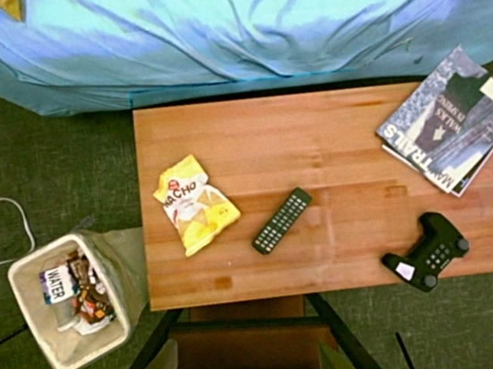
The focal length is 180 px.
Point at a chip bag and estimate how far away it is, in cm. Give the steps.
Position in the image: (202, 222)
Opposite edges: (163, 172), (214, 235)
Apparent size = √((214 - 163)² + (235 - 172)²) = 81 px
True size ≈ 16.7 cm
Distance = focal length · true size / apparent size = 180 · 16.7 / 81 = 37.1 cm
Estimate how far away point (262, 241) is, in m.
0.37
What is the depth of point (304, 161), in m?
0.40
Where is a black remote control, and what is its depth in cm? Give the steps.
Position in the image: (283, 214)
Opposite edges: (257, 251), (305, 191)
Apparent size = √((305 - 257)² + (251 - 191)²) = 77 px
True size ≈ 16.3 cm
Distance = focal length · true size / apparent size = 180 · 16.3 / 77 = 38.1 cm
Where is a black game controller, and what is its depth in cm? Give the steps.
Position in the image: (416, 271)
Opposite edges: (401, 280), (453, 225)
Apparent size = √((453 - 401)² + (280 - 225)²) = 76 px
True size ≈ 15.4 cm
Distance = focal length · true size / apparent size = 180 · 15.4 / 76 = 36.5 cm
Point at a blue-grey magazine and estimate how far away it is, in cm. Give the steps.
Position in the image: (459, 132)
Opposite edges: (417, 87), (486, 151)
Apparent size = √((486 - 417)² + (151 - 87)²) = 94 px
True size ≈ 21.1 cm
Distance = focal length · true size / apparent size = 180 · 21.1 / 94 = 40.4 cm
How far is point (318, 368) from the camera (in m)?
0.46
